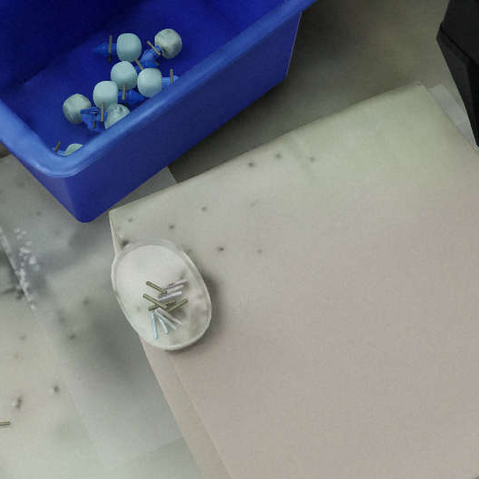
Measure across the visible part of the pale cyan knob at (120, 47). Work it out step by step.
Actual size ≈ 2.4 cm
Edges: (92, 49), (141, 47)
Size in the image = √((141 - 92)² + (49 - 47)²) = 49 px
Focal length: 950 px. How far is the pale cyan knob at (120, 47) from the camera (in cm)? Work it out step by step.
Distance = focal length × actual size / size in the image = 950 × 2.4 / 49 = 46.5 cm
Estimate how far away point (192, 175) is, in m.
0.436
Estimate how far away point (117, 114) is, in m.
0.436
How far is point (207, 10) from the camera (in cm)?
47.4
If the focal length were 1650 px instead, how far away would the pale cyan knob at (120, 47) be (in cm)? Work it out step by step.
Distance = focal length × actual size / size in the image = 1650 × 2.4 / 49 = 80.8 cm
